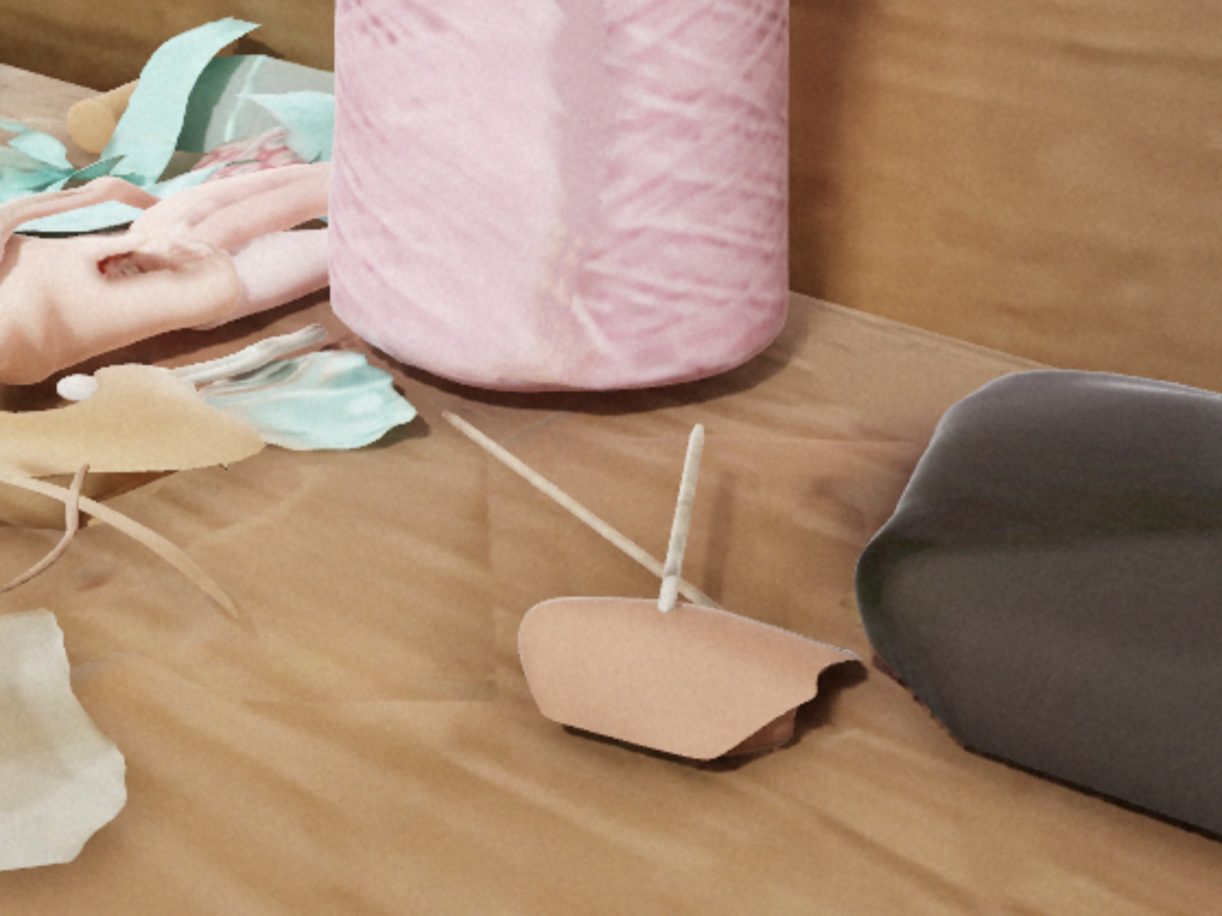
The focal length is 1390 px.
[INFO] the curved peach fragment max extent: 49 millimetres
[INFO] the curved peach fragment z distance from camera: 232 millimetres
